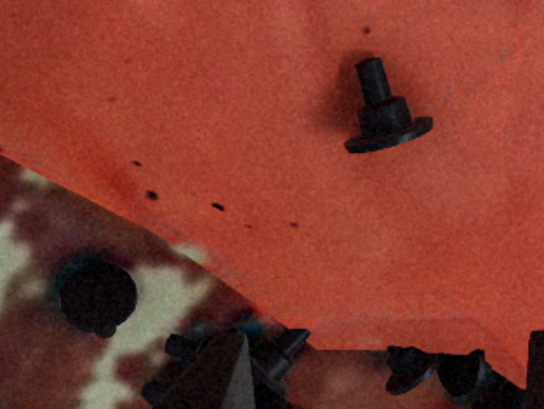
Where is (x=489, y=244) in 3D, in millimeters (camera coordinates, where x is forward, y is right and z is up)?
(190, 37, -7)

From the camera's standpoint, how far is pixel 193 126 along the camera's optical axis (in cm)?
17.7

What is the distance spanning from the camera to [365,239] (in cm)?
19.2

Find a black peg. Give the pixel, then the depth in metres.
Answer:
(395, 113), 0.166 metres

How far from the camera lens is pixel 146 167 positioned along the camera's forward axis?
0.185 metres

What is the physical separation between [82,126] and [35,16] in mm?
21

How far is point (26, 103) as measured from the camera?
0.580ft

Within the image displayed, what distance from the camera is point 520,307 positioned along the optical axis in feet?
0.657

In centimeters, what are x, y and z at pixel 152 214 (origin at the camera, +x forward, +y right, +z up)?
(19.6, -2.1, -0.2)

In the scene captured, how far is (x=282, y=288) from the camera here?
0.208 metres

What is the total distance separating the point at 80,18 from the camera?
0.166 m

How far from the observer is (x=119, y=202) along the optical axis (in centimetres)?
19.5
